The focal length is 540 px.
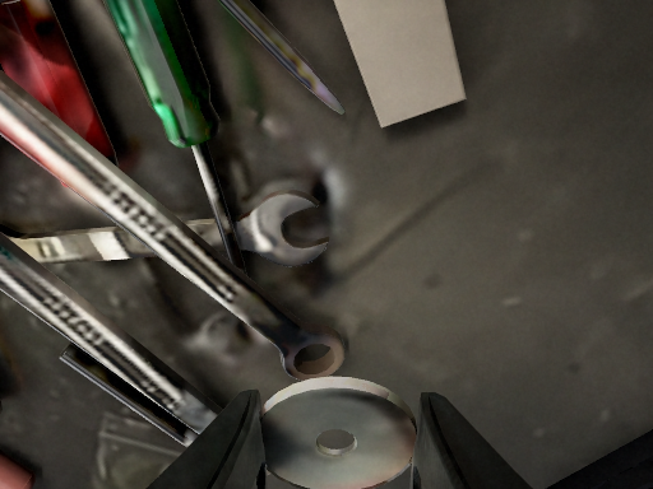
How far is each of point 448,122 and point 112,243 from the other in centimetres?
11.9

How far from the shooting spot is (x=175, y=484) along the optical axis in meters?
0.06

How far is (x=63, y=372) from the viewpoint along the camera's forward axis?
8.71 inches

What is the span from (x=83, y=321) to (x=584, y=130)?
6.60 inches

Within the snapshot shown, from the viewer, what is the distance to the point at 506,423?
0.745 feet

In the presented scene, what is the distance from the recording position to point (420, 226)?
7.29 inches

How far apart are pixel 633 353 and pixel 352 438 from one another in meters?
0.12

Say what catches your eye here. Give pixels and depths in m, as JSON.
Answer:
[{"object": "ring spanner", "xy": [183, 254], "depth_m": 0.165}, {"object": "beige flat bar", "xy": [406, 87], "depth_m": 0.155}, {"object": "green screwdriver", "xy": [148, 42], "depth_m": 0.142}, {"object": "open spanner", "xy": [253, 231], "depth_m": 0.182}]

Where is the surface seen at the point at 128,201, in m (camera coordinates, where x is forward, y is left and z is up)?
(0.152, 0.056, 0.012)

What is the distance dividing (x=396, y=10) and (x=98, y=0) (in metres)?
0.08

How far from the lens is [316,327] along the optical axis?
0.649ft

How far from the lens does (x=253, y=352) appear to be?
0.700ft

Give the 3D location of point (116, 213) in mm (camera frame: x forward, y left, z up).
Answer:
(153, 59, 9)

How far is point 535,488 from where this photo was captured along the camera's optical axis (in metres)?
0.24

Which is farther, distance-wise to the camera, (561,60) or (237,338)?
(237,338)

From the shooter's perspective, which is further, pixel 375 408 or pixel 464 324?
pixel 464 324

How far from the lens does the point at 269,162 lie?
0.18 m
